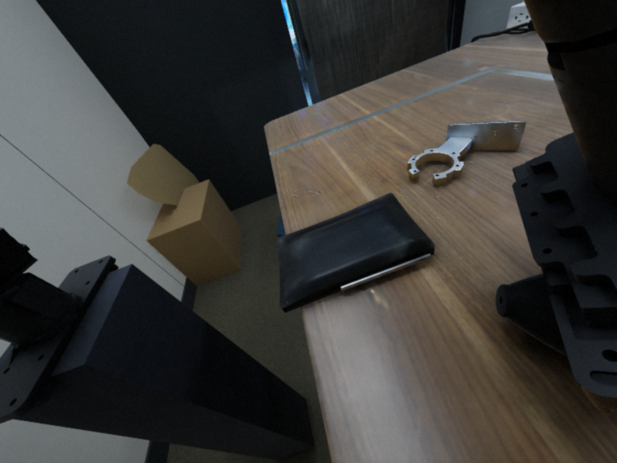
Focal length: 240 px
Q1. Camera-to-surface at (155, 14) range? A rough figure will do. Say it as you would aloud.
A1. Four feet.

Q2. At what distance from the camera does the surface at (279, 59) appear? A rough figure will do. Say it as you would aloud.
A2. Five feet.

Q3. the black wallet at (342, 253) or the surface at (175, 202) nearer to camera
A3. The black wallet at (342, 253).

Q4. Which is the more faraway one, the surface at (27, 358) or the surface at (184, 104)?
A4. The surface at (184, 104).

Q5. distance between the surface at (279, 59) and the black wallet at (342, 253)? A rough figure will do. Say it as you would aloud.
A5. Six feet.

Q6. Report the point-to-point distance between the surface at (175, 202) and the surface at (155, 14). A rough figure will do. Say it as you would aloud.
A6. Three feet.

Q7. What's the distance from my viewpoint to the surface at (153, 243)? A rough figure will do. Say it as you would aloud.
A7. Four feet.

